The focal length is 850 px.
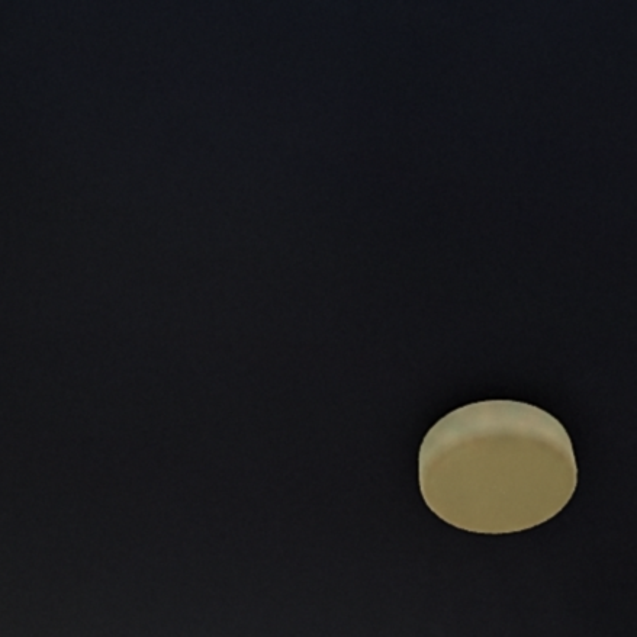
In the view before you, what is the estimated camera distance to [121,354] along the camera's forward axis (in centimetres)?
14.1

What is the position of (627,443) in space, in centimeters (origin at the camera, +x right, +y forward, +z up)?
(5.5, 14.6, -2.2)

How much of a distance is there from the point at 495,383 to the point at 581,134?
4.6 centimetres

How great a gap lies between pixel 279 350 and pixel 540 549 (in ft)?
0.233

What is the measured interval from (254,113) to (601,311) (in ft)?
0.198

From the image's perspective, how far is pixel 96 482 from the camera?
162mm

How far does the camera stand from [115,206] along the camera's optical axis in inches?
4.85

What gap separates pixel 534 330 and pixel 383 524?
0.180ft

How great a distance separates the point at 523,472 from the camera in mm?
138

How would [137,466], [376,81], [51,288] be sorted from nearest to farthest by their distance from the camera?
[376,81]
[51,288]
[137,466]

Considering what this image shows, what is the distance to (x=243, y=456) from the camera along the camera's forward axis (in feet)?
0.508

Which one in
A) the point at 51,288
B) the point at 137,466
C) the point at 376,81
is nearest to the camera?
the point at 376,81

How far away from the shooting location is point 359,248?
0.409ft

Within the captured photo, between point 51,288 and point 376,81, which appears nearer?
point 376,81

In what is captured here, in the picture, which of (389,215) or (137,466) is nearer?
(389,215)

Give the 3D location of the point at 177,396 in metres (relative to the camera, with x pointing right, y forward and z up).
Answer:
(-0.024, 0.146, -0.013)

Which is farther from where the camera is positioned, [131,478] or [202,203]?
[131,478]

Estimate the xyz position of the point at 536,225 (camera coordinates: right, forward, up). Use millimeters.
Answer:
(31, 120, 13)

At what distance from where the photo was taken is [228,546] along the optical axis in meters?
0.172

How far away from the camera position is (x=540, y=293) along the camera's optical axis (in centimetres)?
12.7

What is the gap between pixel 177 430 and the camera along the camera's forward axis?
5.97 inches

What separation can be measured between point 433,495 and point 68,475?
68mm

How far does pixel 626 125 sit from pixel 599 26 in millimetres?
14
